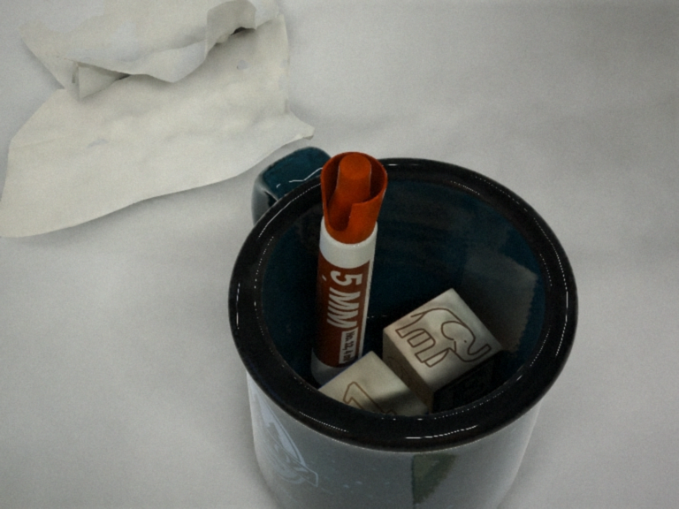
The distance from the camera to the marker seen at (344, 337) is 38.9 centimetres.
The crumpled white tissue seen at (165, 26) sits 54.1 centimetres from the camera.
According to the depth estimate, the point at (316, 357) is 40.8 centimetres from the camera.
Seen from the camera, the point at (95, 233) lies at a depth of 47.9 centimetres.
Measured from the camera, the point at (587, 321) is 45.6 centimetres away.
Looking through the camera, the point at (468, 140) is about 50.7 centimetres away.
